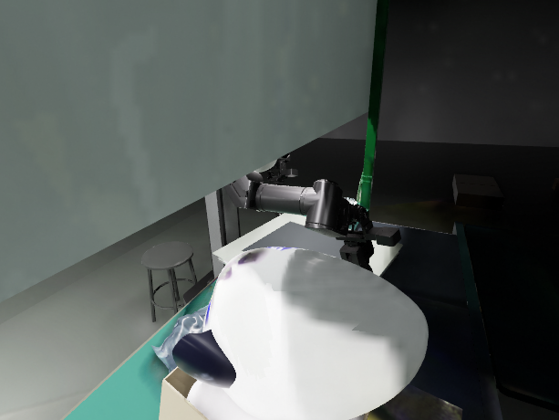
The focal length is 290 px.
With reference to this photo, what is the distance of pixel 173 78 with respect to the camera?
297 millimetres

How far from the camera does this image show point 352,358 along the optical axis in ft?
1.424

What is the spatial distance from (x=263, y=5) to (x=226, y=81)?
0.506ft

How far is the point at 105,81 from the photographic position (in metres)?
0.232

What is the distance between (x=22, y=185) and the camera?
0.192 metres

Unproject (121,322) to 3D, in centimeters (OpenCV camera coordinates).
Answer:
(-98.1, 69.5, 179.4)

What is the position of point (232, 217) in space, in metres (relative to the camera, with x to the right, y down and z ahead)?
(-0.231, 0.036, 1.425)

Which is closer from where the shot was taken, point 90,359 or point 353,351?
point 353,351

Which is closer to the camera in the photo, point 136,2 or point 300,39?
point 136,2

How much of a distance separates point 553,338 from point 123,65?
1.101 meters

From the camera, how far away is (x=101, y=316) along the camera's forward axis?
1.844 metres

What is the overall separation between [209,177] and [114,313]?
1.917 metres

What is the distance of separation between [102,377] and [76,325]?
0.500m

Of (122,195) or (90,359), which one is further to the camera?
(90,359)

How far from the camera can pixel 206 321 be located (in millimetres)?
552

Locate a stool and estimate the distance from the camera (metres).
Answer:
(166, 251), 1.685 metres

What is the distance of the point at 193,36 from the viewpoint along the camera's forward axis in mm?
313

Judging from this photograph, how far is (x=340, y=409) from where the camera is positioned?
1.446 feet
